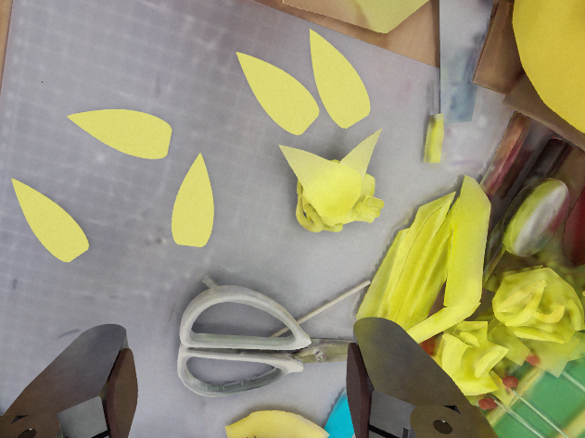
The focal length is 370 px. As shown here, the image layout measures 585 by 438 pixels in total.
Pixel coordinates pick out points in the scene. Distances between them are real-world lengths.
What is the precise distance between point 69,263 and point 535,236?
0.997ft

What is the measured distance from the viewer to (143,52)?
0.660 feet

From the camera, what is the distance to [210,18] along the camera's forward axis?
20.4 centimetres

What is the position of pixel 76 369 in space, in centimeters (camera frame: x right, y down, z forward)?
(-8.2, 5.6, 12.8)

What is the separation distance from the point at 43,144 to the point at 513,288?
303 millimetres

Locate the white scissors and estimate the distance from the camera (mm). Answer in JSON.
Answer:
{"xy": [236, 345], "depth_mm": 236}

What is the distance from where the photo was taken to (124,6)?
0.637 feet

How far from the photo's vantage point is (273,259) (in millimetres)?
246

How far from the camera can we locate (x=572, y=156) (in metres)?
0.261

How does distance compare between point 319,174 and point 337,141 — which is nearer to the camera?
point 319,174

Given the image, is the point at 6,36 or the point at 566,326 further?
the point at 566,326

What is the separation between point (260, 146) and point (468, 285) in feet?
0.527

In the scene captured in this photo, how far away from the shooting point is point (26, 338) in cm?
22.7

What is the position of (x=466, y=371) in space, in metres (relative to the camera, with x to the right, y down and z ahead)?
(0.113, 0.103, 0.259)

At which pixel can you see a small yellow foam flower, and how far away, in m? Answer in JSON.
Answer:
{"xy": [344, 181], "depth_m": 0.211}

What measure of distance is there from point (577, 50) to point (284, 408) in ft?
0.918

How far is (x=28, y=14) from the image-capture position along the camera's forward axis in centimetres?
18.6

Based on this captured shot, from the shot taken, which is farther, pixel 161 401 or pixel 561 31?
pixel 161 401

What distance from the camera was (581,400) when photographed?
0.230 m

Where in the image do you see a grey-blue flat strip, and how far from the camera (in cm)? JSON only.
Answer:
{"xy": [455, 36], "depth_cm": 22.8}
